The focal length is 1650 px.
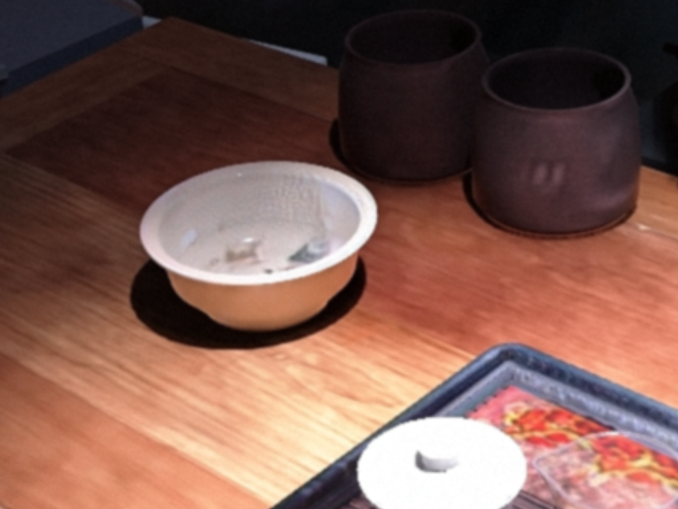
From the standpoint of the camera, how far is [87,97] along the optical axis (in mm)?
1530

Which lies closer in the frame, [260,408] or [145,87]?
[260,408]

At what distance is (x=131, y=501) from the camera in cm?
102.6

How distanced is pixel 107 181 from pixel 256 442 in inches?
15.50

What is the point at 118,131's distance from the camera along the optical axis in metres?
1.47

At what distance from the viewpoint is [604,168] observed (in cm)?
123.2

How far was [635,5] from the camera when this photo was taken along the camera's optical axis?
9.435ft

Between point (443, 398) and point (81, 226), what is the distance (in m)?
0.43

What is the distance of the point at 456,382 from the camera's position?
1.01 meters

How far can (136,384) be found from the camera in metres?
1.13

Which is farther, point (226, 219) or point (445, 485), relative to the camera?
point (226, 219)

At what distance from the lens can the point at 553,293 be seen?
1196 millimetres

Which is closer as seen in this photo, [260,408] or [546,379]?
[546,379]

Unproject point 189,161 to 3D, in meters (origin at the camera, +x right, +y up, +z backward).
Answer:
(-0.128, 0.079, -1.408)

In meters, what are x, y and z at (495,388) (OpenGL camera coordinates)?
(0.097, -0.084, -1.028)

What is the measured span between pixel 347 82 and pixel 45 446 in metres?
0.42

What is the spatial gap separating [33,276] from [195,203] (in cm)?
14.2
